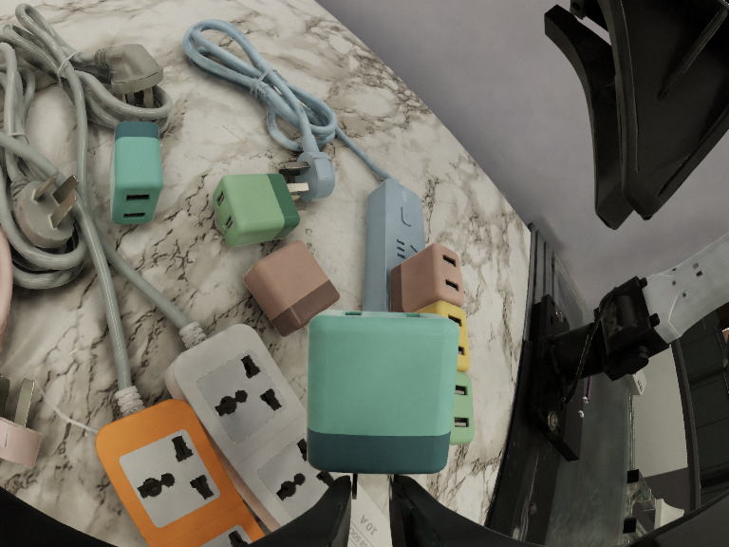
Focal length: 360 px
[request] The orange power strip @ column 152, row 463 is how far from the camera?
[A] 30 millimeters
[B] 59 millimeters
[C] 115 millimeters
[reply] [C]
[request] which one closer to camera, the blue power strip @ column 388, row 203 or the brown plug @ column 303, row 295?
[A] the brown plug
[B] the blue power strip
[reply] [A]
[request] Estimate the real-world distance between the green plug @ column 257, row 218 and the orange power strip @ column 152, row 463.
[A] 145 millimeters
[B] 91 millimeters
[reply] [A]
